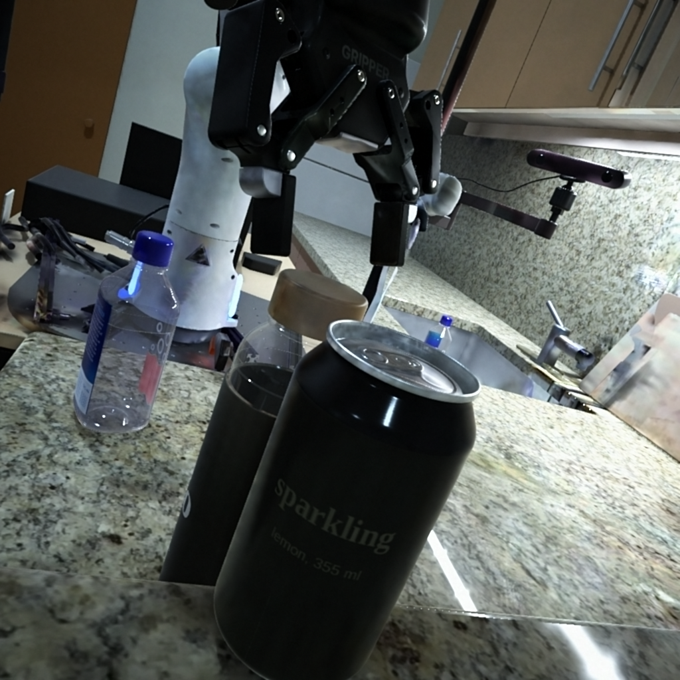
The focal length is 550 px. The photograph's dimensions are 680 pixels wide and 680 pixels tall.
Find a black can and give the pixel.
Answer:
[296, 593]

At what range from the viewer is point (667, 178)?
1376 mm

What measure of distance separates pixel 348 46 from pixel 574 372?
139.9 cm

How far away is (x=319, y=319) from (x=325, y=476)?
0.389 ft

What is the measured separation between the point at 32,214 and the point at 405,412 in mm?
1229

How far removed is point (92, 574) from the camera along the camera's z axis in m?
0.352

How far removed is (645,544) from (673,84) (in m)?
0.850

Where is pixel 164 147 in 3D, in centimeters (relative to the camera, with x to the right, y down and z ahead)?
(-45.3, -49.6, 141.5)

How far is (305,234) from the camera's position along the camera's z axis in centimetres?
210.1

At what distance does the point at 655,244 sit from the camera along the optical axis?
1.358 meters

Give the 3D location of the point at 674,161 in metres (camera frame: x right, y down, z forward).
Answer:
(0.834, -0.445, 1.368)

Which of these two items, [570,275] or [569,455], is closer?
[569,455]

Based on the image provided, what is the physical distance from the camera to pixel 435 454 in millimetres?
162

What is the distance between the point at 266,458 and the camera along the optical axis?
0.611 ft

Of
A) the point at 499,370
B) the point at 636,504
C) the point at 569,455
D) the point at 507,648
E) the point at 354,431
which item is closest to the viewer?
the point at 354,431

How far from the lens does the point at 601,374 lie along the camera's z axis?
129.7 cm

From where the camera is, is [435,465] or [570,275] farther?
[570,275]

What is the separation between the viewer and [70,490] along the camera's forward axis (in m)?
0.413
